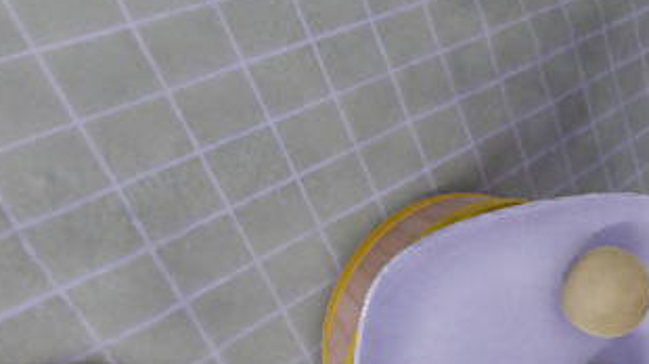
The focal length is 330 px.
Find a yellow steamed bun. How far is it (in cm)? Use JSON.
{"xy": [618, 300], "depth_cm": 18.3}
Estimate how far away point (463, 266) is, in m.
0.189
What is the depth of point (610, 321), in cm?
18.6
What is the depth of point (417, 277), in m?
0.173
